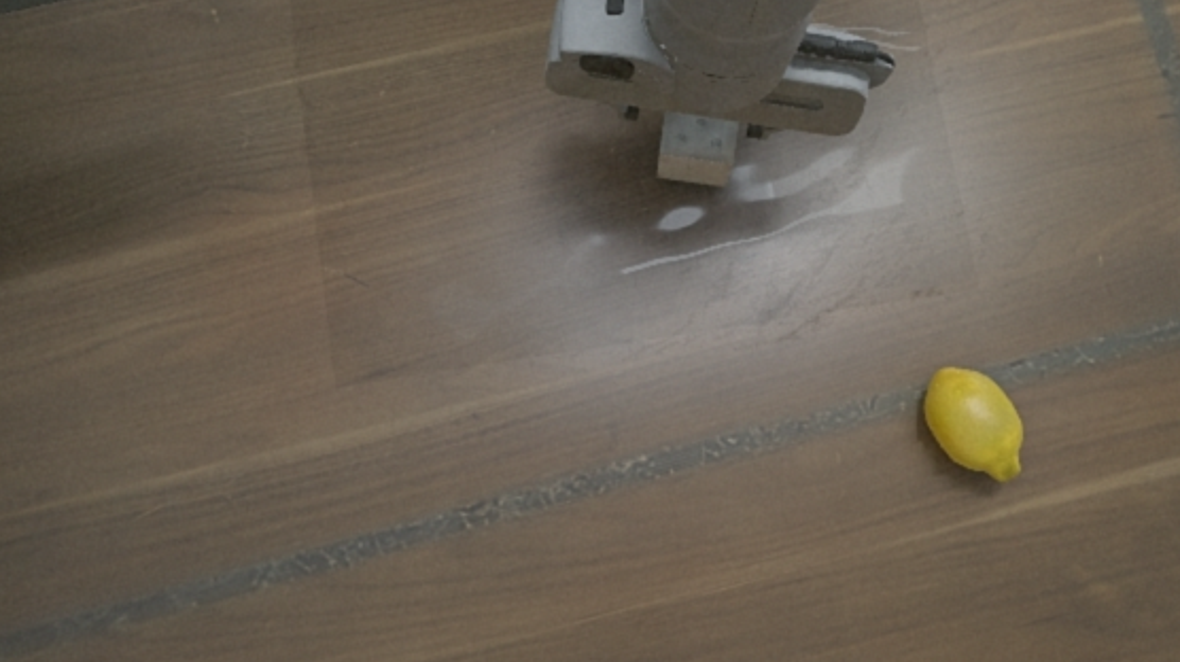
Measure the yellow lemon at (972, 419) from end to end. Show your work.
Actual size ≈ 8.7 cm
Endpoints: (936, 371), (1014, 475)
Size in pixels = √((1014 - 936)² + (475 - 371)²) = 130 px
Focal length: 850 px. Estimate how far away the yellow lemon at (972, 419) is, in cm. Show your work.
Distance from the camera = focal length · actual size / size in pixels = 850 · 8.7 / 130 = 56.9 cm
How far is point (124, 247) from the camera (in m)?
0.656
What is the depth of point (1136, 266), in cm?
65.2
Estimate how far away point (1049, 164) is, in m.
0.662
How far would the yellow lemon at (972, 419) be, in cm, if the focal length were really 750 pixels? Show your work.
Distance from the camera = focal length · actual size / size in pixels = 750 · 8.7 / 130 = 50.2 cm
